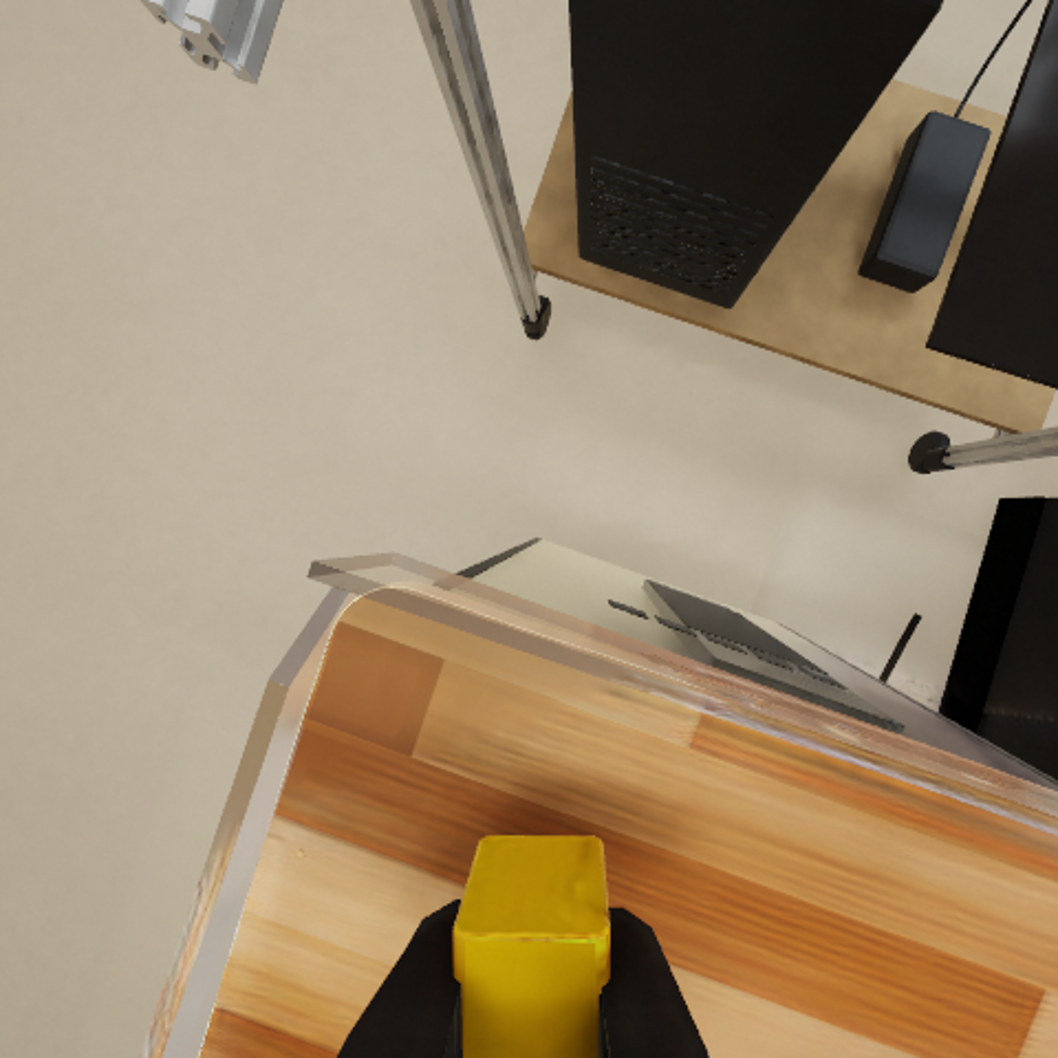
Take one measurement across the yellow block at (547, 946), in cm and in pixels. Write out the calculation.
True size ≈ 2.8 cm
Edges: (454, 946), (610, 946)
Size in pixels = 610 - 454 = 156 px
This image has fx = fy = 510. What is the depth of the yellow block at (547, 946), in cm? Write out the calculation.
Depth = focal length · true size / size in pixels = 510 · 2.8 / 156 = 9.2 cm
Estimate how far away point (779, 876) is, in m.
0.145
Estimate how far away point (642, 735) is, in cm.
14.5
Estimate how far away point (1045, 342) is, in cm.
9.7
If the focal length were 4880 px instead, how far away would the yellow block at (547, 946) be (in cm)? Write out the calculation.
Depth = focal length · true size / size in pixels = 4880 · 2.8 / 156 = 87.6 cm
